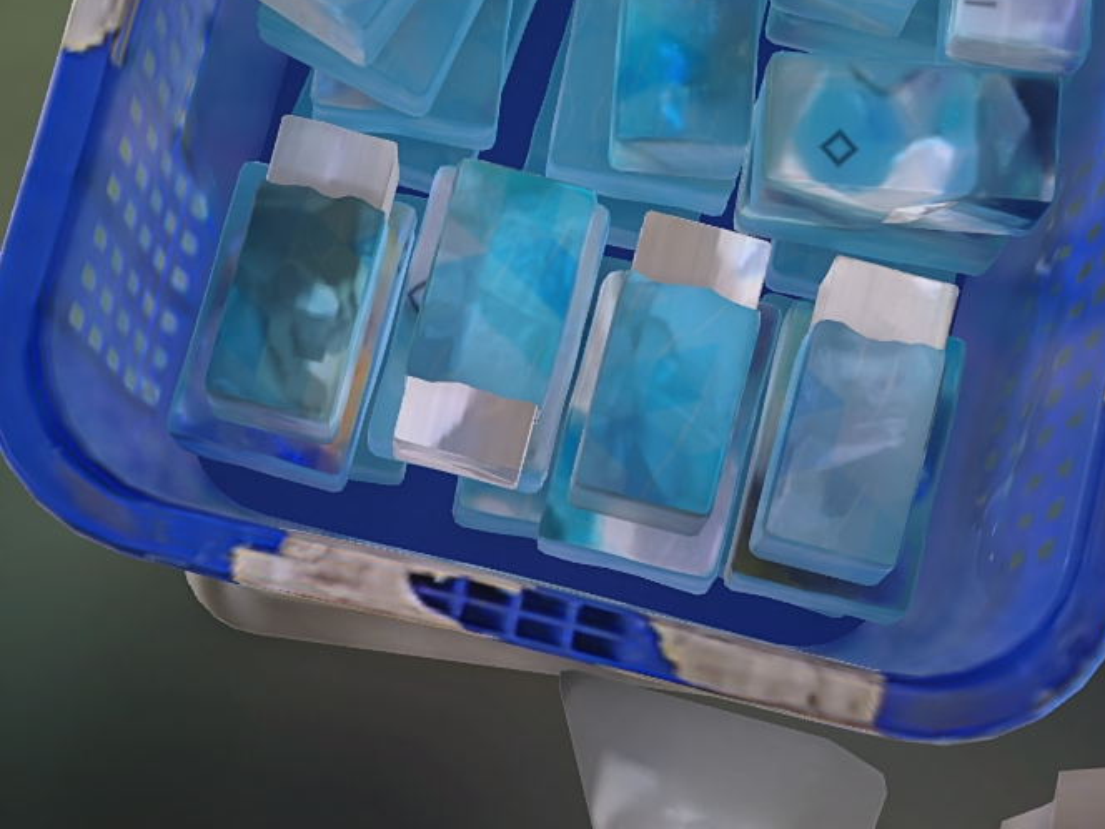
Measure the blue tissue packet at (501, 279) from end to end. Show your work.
Actual span ~ 10.4 cm
Endpoints: (474, 387), (529, 173)
Span in pixels = sqrt((529 - 474)**2 + (387 - 173)**2) = 221 px
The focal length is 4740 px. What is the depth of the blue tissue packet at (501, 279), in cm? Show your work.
Distance = focal length * actual span / span in pixels = 4740 * 10.4 / 221 = 223.1 cm
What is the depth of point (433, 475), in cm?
242.7
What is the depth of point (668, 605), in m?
2.42
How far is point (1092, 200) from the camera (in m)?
2.20
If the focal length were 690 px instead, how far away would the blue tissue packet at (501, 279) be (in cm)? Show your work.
Distance = focal length * actual span / span in pixels = 690 * 10.4 / 221 = 32.5 cm
